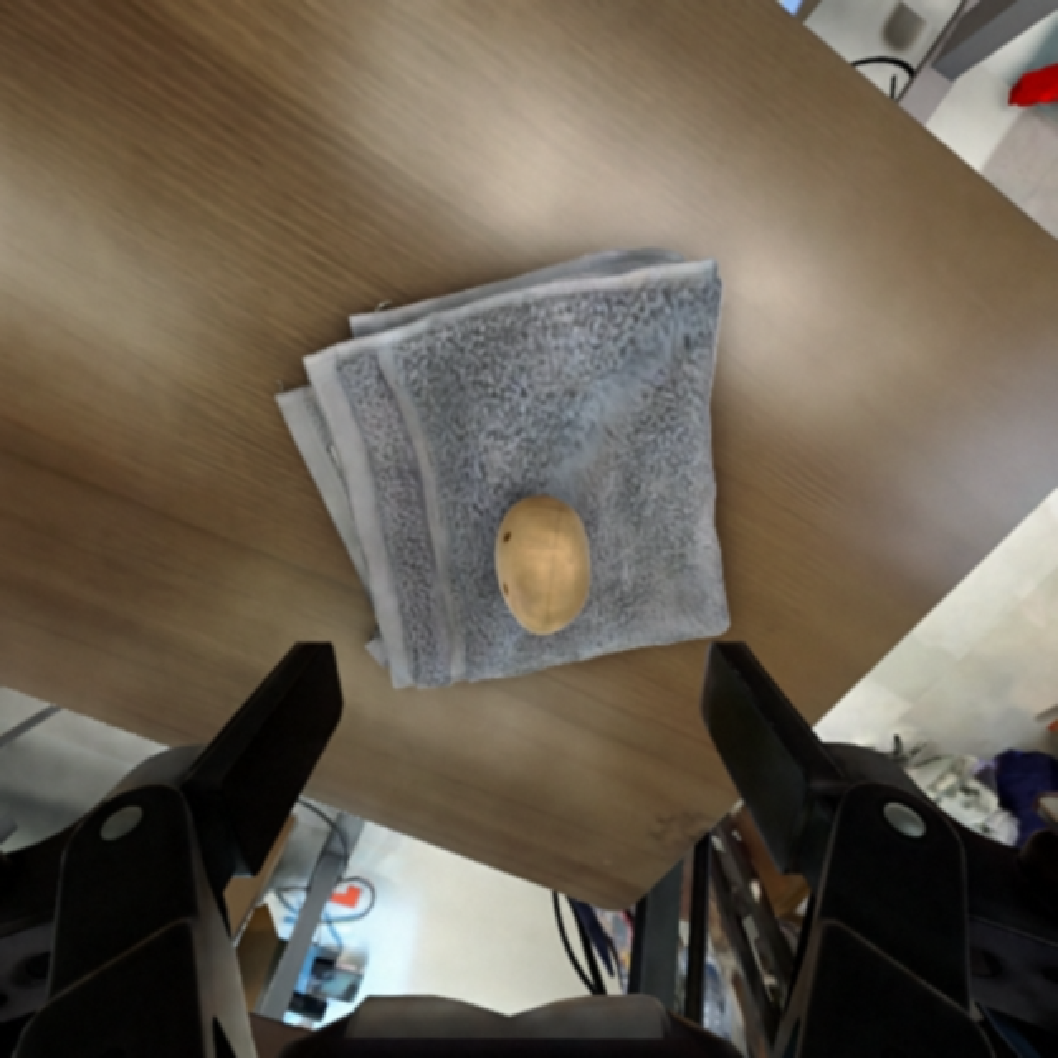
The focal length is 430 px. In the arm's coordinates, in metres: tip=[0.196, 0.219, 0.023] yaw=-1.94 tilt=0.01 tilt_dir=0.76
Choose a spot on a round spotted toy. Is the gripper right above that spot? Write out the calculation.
Round spotted toy: pixel (538, 582)
Going straight down, the gripper lands at: (524, 579)
Error right in the image: about 0.004 m
Error up in the image: about 0.001 m
Image right, in the arm's axes = (cos(yaw), sin(yaw)) = (cos(-1.94), sin(-1.94)) = (-0.361, -0.933)
Image up, in the arm's axes = (-sin(yaw), cos(yaw)) = (0.933, -0.361)
Move = error right * image right + error up * image up = 0.004 * (-0.361, -0.933) + 0.001 * (0.933, -0.361) = (-0.001, -0.004) m
Target = tip + move = (0.196, 0.219) + (-0.001, -0.004) = (0.195, 0.215) m
Distance to move = sqrt((-0.001)^2 + (-0.004)^2) = 0.004 m
Lined up (within 0.02 m)? 0.004 < 0.02, so yes
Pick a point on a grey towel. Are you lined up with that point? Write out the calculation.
Grey towel: pixel (473, 419)
Going straight down, the gripper lands at: (524, 579)
Error right in the image: about -0.020 m
Error up in the image: about 0.050 m
Image right, in the arm's axes = (cos(yaw), sin(yaw)) = (cos(-1.94), sin(-1.94)) = (-0.361, -0.933)
Image up, in the arm's axes = (-sin(yaw), cos(yaw)) = (0.933, -0.361)
Move = error right * image right + error up * image up = -0.020 * (-0.361, -0.933) + 0.050 * (0.933, -0.361) = (0.054, 0.001) m
Target = tip + move = (0.196, 0.219) + (0.054, 0.001) = (0.250, 0.220) m
Distance to move = sqrt(0.054^2 + 0.001^2) = 0.054 m
Lined up (within 0.02 m)? 0.054 >= 0.02, so no
